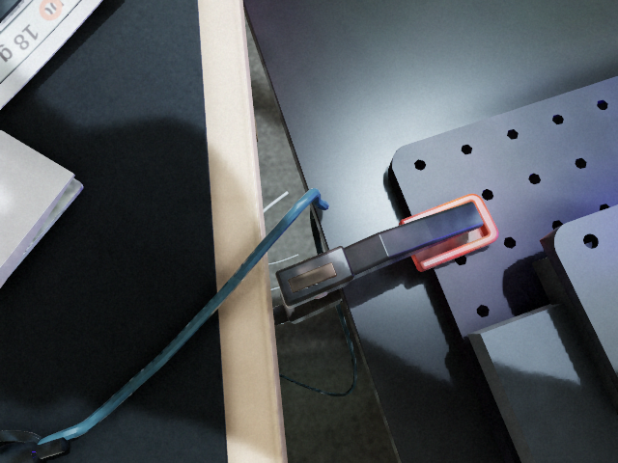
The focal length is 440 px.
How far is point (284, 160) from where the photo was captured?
100.9 centimetres

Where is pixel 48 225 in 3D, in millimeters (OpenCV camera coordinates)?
(-111, -3, 188)

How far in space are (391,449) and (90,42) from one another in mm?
874

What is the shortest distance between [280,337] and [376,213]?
2.397ft

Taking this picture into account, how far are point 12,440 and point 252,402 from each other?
90 mm

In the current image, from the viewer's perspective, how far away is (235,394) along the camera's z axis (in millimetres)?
180

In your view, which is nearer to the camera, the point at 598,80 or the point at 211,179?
the point at 211,179

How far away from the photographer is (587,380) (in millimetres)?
178

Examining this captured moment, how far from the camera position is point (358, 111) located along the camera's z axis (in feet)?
0.79

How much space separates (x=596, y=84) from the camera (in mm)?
231

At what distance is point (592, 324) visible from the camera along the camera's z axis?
0.549ft

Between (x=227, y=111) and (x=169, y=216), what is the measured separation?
0.06 meters

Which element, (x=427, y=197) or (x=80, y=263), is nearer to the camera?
(x=80, y=263)

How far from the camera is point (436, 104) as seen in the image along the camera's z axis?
0.24 meters

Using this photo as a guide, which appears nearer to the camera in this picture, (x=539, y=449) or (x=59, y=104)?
(x=539, y=449)

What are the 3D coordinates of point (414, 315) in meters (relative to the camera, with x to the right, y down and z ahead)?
(0.052, 0.041, 0.215)

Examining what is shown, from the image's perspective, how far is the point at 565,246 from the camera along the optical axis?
17.5cm
